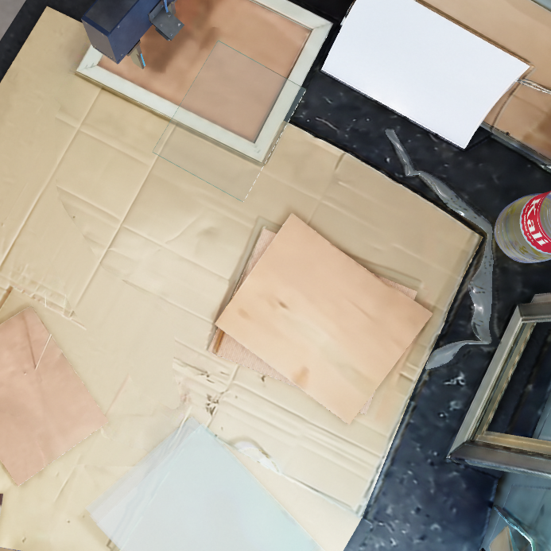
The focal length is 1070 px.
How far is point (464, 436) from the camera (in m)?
1.528
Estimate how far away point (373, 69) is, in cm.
158.7
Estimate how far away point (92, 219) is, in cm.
153.1
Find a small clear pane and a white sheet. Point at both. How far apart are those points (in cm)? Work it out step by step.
Small clear pane: at (230, 125), depth ≈ 156.8 cm
White sheet: at (436, 97), depth ≈ 158.0 cm
Gap in the image plane ≈ 30.7 cm
Depth gap = 158.0 − 156.8 = 1.2 cm
Straight-line distance = √(gap in the image plane² + depth gap²) = √(30.7² + 1.2²) = 30.7 cm
